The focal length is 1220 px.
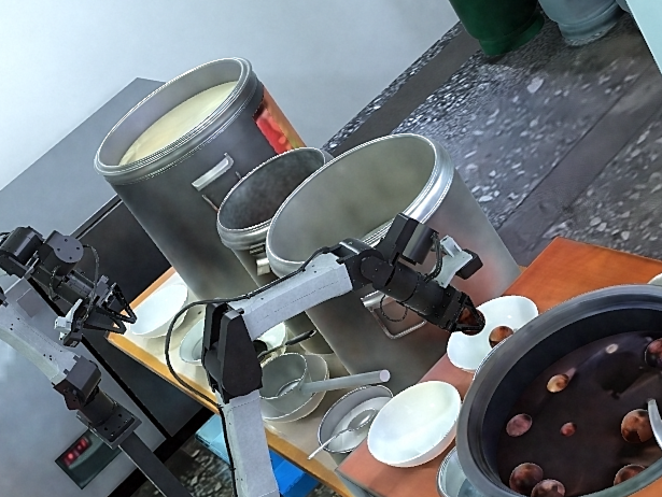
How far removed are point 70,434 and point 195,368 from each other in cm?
91.0

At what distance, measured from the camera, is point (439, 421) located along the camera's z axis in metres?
2.030

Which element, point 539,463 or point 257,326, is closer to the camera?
point 539,463

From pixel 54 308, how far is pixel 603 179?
1.677 m

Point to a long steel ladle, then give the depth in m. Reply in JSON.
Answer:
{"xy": [281, 391], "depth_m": 2.574}

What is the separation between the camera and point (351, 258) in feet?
6.072

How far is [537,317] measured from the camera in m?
1.675

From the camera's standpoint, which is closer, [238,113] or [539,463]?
[539,463]

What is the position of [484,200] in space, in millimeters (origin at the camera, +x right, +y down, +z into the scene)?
(505, -157, 3985)

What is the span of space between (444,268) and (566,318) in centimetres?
34.1

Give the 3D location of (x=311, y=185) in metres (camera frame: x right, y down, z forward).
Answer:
(-0.038, -0.124, 2.407)

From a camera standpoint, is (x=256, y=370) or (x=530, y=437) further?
(x=256, y=370)

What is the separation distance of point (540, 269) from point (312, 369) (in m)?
0.589

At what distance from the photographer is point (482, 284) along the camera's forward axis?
220.1 centimetres

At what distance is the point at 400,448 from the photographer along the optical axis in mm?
2028

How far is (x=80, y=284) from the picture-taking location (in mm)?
2359

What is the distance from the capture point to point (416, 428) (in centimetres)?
204.9

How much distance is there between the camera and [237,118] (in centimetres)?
275.2
